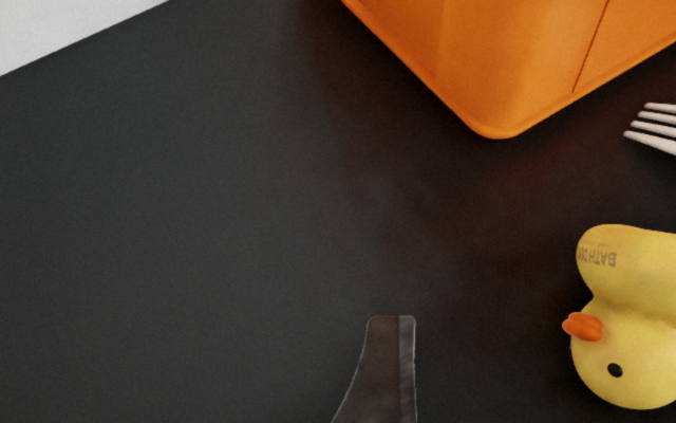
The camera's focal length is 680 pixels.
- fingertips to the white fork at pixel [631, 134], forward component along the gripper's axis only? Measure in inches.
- 4.3 inches
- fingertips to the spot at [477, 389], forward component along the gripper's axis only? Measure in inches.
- 1.7 inches
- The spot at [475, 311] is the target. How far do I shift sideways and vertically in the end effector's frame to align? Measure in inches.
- left by 0.4 inches / down by 1.1 inches
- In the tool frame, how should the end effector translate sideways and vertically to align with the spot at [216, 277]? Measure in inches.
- left by 3.3 inches / down by 0.9 inches
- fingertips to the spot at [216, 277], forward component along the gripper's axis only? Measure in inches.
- 2.8 inches
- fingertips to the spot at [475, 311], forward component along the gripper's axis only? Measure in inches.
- 2.5 inches
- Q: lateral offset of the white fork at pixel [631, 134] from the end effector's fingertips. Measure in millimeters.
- right by 43 millimeters
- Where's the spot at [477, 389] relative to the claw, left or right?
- left
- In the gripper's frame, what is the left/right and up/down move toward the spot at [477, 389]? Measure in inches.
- left by 0.5 inches / down by 1.6 inches
